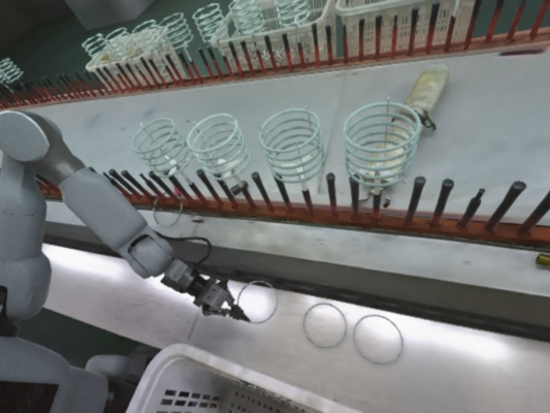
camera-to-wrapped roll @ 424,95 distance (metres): 0.762
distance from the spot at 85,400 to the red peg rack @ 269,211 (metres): 0.612
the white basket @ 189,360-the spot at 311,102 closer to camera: white basket @ 189,360
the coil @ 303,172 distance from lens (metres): 0.505
